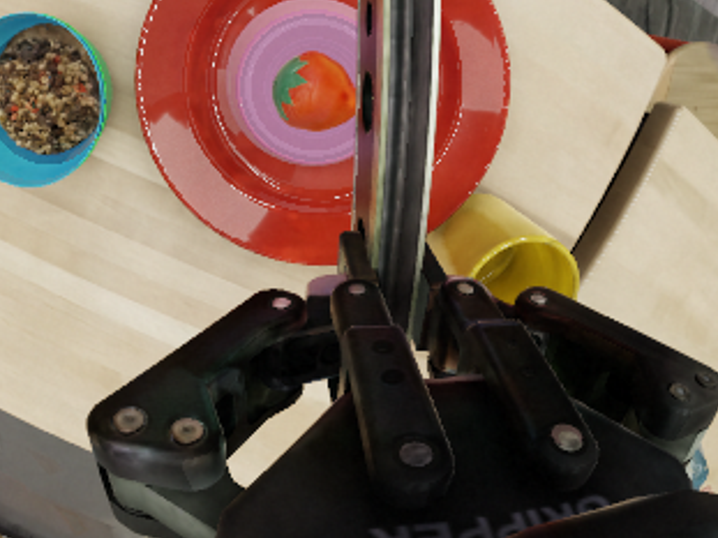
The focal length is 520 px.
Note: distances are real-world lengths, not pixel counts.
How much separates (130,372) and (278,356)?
37.2 cm

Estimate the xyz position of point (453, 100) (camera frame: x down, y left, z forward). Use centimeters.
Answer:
(-11.8, -7.0, 35.1)

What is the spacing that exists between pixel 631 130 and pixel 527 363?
1.259 ft

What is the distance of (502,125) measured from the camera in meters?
0.35

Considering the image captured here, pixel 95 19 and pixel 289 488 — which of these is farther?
pixel 95 19

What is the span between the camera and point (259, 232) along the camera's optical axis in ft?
1.19

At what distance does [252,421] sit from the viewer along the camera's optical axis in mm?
111

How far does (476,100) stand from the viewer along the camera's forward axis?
346 mm

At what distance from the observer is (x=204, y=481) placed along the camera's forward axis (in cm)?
7.6

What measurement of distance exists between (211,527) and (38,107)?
336 millimetres

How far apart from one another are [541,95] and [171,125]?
277 mm

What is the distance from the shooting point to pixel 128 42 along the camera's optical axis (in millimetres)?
313

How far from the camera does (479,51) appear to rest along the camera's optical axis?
1.084 feet

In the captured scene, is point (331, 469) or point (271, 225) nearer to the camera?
point (331, 469)

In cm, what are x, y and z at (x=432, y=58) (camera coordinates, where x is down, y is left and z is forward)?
(-5.0, -1.9, 11.7)

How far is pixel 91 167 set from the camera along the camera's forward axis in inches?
13.66

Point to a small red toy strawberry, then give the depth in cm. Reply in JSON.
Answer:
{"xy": [296, 95], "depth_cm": 25.4}

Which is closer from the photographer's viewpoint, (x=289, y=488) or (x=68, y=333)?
(x=289, y=488)
